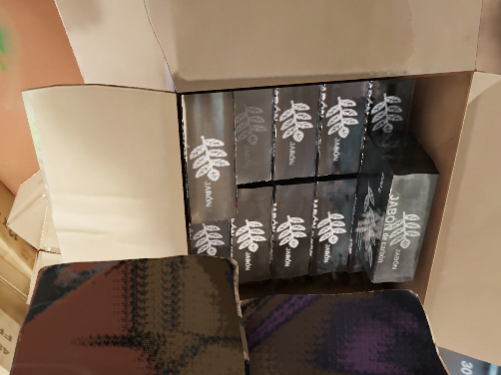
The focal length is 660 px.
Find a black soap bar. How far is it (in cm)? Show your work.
Pixel: (330, 210)
Opposite edges: (312, 223), (351, 225)
Apparent size = √((351 − 312)² + (225 − 223)²) = 39 px
Actual size ≈ 3.5 cm
Depth = focal length × actual size / apparent size = 660 × 3.5 / 39 = 59.2 cm
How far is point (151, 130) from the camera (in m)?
0.41
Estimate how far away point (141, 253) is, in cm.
47.1
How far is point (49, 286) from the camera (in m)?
0.11
